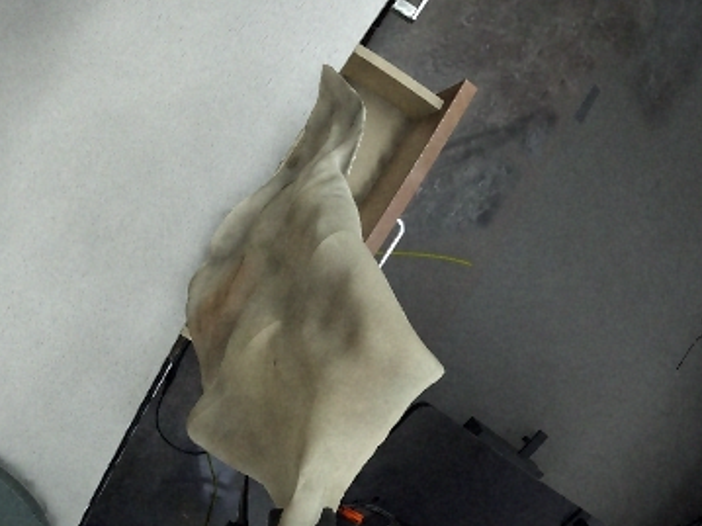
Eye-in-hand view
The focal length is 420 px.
**Question:** Estimate how far from the lens the point at (384, 409) is. (Unit: cm)
**Answer:** 10.6 centimetres.

**Question:** Compare the depth of the cloth near (274, 276) and the point at (2, 12); which is closer to the camera?
**Answer:** The cloth near (274, 276).

**Question:** What is the depth value of the point at (575, 51) (cm)?
**Answer:** 127.1 centimetres.

